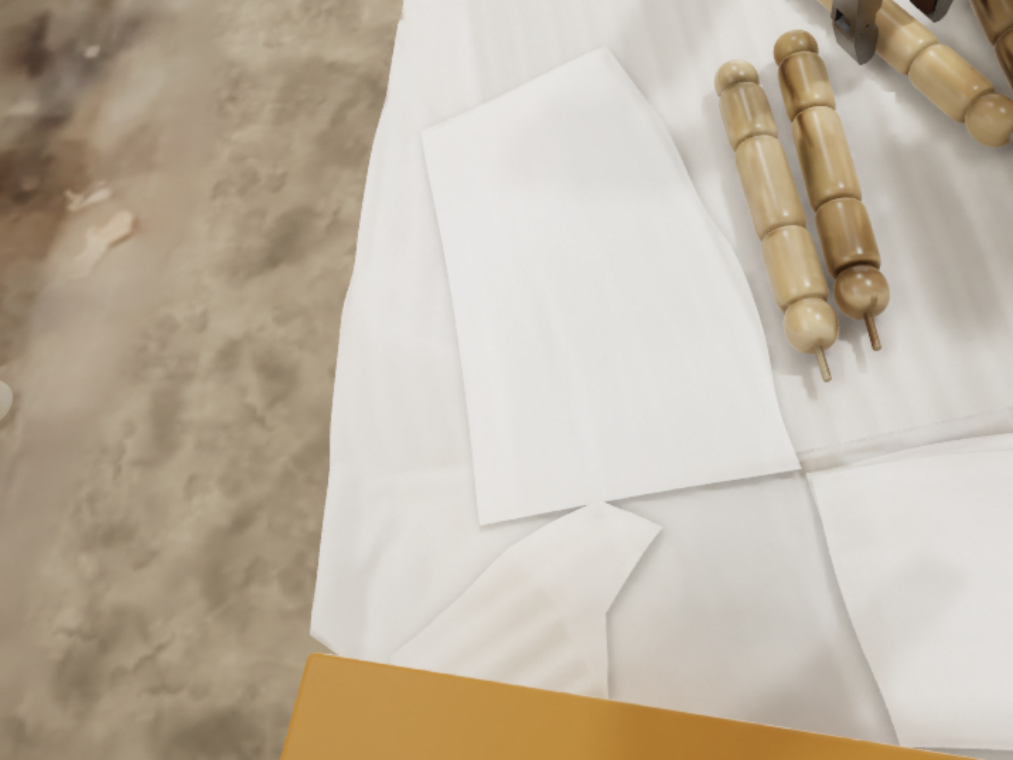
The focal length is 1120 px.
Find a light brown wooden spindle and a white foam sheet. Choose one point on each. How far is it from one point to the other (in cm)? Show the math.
Light brown wooden spindle: at (909, 50), depth ≈ 107.6 cm
White foam sheet: at (593, 346), depth ≈ 104.4 cm
Difference in the image plane ≈ 41.6 cm
Depth difference = 107.6 - 104.4 = 3.2 cm
Total distance = sqrt(difference in the image plane^2 + depth difference^2) = sqrt(41.6^2 + 3.2^2) = 41.7 cm
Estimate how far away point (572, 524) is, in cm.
95.9
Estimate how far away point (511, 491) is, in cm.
99.7
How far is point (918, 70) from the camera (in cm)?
106.8
